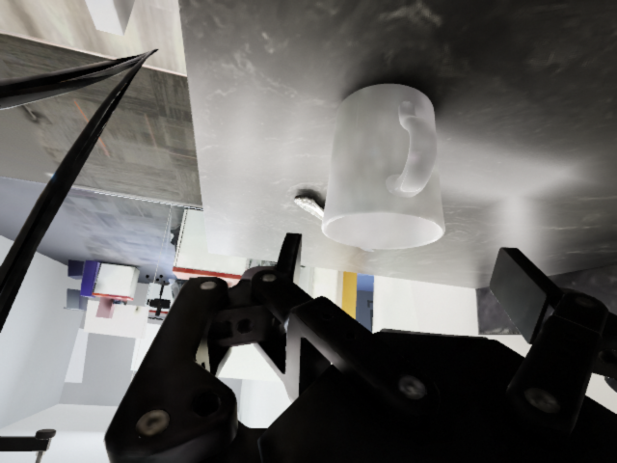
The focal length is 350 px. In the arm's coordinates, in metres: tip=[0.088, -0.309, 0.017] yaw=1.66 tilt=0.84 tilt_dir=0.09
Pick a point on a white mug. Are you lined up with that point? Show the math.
White mug: pixel (379, 123)
Going straight down, the gripper lands at: (392, 189)
Error right in the picture ≈ -0.007 m
Error up in the picture ≈ -0.006 m, after correcting for the viewing angle (in raw pixels, the point is above the landing spot)
Picture right, in the arm's axes = (cos(yaw), sin(yaw)) = (cos(1.66), sin(1.66)) = (-0.089, 0.996)
Picture up, in the arm's axes = (-sin(yaw), cos(yaw)) = (-0.996, -0.089)
Move = error right · picture right + error up · picture up = -0.007 · (-0.089, 0.996) + (-0.006) · (-0.996, -0.089) = (0.007, -0.006) m
Goal = tip + move = (0.088, -0.309) + (0.007, -0.006) = (0.095, -0.315) m
Length of the move = √(0.007² + (-0.006)²) = 0.009 m
Lined up (within 0.02 m)? 0.009 < 0.02, so yes
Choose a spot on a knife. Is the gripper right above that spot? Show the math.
Knife: pixel (304, 200)
Going straight down, the gripper lands at: (392, 189)
Error right in the picture ≈ -0.057 m
Error up in the picture ≈ -0.177 m
Picture right, in the arm's axes = (cos(yaw), sin(yaw)) = (cos(1.66), sin(1.66)) = (-0.089, 0.996)
Picture up, in the arm's axes = (-sin(yaw), cos(yaw)) = (-0.996, -0.089)
Move = error right · picture right + error up · picture up = -0.057 · (-0.089, 0.996) + (-0.177) · (-0.996, -0.089) = (0.181, -0.041) m
Goal = tip + move = (0.088, -0.309) + (0.181, -0.041) = (0.269, -0.350) m
Length of the move = √(0.181² + (-0.041)²) = 0.186 m
Lined up (within 0.02 m)? 0.186 ≥ 0.02, so no
